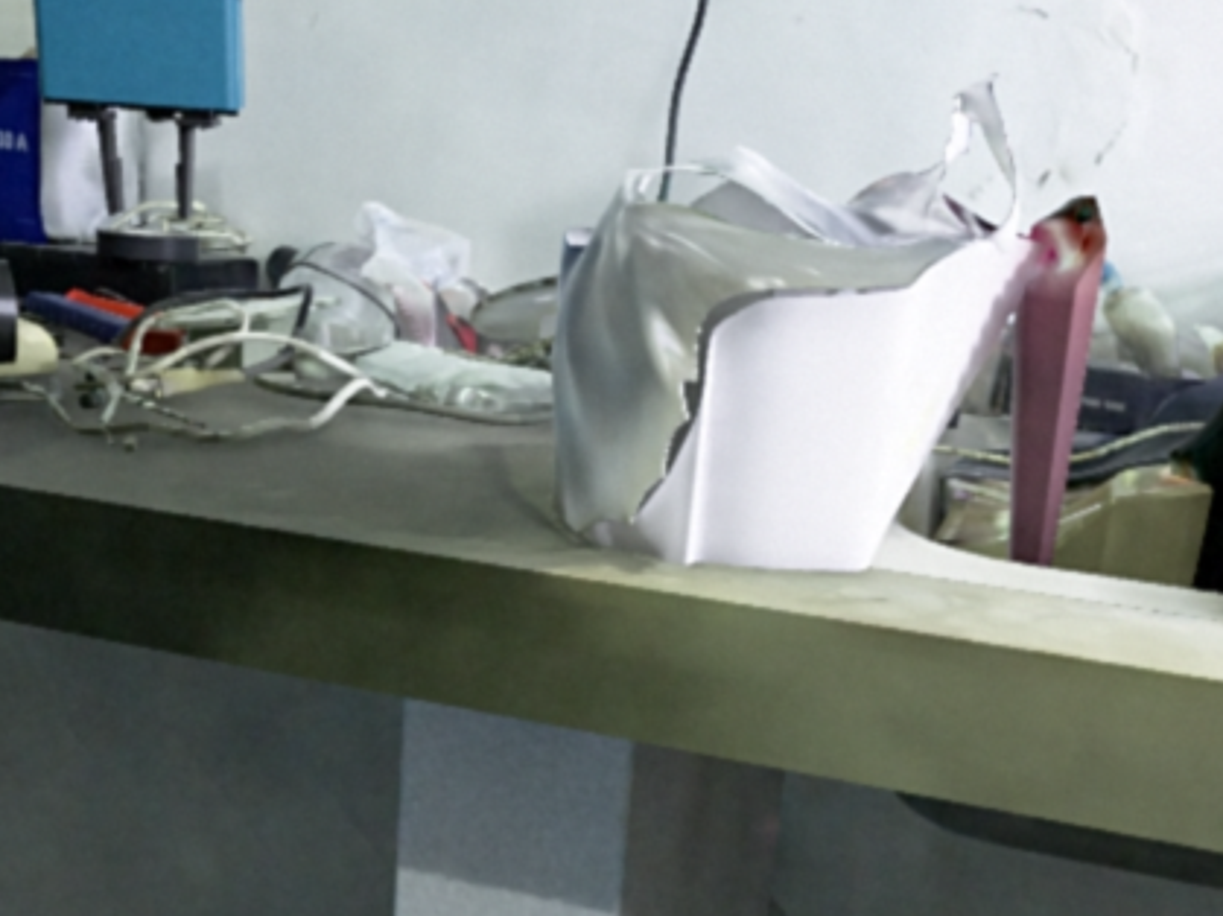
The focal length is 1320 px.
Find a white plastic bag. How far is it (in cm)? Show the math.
Location: (795, 433)
Endpoints: (555, 420), (1021, 296)
Size in pixels = √((1021 − 555)² + (420 − 296)²) = 482 px
True size ≈ 20.0 cm
Depth = focal length × true size ÷ size in pixels = 1320 × 20.0 ÷ 482 = 54.8 cm
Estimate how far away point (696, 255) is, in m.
0.502
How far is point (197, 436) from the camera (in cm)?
65.4
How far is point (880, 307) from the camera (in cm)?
50.2
